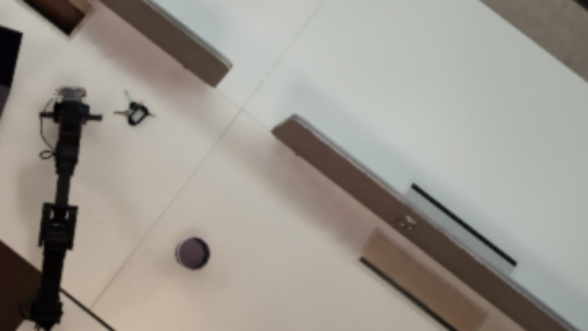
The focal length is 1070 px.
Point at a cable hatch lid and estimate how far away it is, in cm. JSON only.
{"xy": [384, 253], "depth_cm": 300.3}
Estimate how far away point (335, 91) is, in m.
3.081
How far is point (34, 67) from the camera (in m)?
3.013
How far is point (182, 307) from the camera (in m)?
2.922
